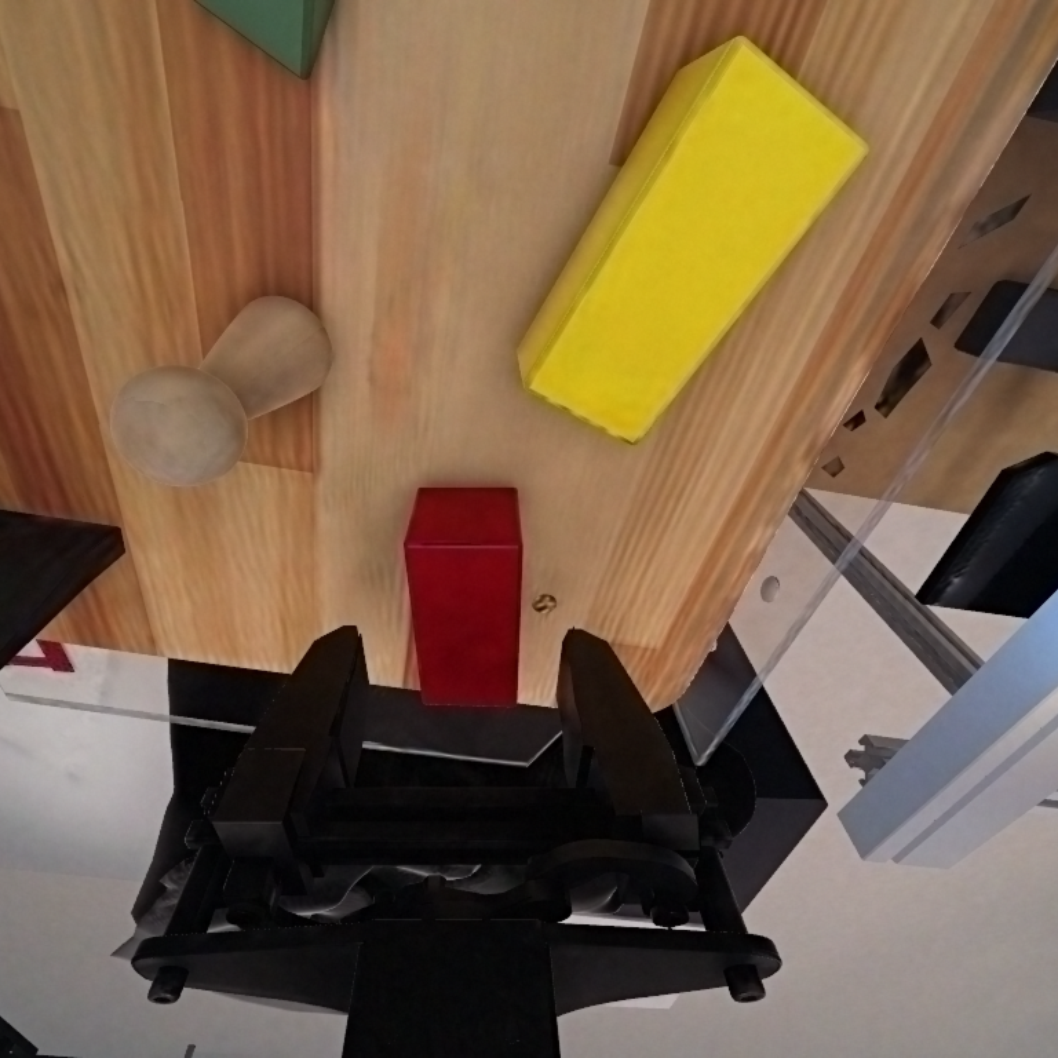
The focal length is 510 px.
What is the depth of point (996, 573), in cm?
18.7
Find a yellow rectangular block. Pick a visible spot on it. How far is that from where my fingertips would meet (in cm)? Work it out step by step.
Where the fingertips would meet: at (463, 660), depth: about 13.7 cm
Yellow rectangular block: at (712, 148), depth: about 8.2 cm
Forward = object depth - fingertip depth = 8.2 - 13.7 = -5.5 cm
Right of the fingertips: about 4.1 cm
Down from the fingertips: about -9.6 cm
Distance = sqrt(forward^2 + right^2 + down^2) = sqrt((-5.5)^2 + 4.1^2 + (-9.6)^2) = 11.8 cm
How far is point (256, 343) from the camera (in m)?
0.105
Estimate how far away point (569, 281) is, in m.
0.105
